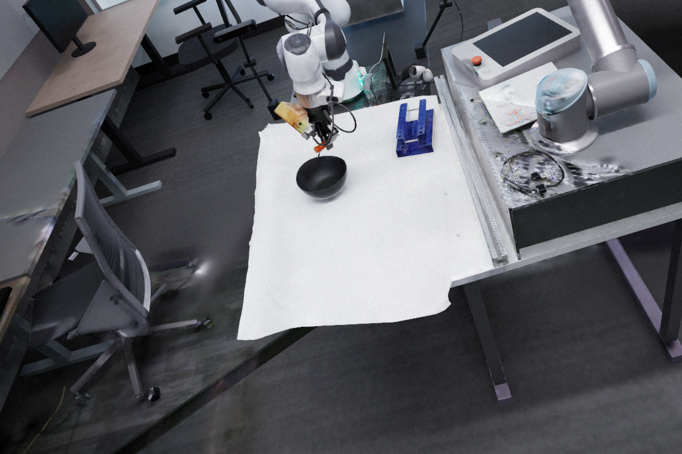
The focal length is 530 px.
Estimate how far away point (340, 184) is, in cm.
167.3
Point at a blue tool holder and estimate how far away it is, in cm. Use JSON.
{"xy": [419, 138], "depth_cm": 171.8}
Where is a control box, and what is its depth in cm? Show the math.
Pixel: (502, 45)
Endpoints: (463, 73), (567, 23)
Apparent span = √((567 - 463)² + (73 - 23)²) = 115 px
Actual span ≈ 33.3 cm
Distance from the camera = focal length × actual span / apparent span = 530 × 33.3 / 115 = 153.5 cm
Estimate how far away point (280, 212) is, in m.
1.73
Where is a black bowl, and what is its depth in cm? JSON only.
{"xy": [328, 183], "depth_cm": 176.5}
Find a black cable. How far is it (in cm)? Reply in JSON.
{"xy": [539, 188], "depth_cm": 120.7}
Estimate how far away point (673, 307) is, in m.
1.76
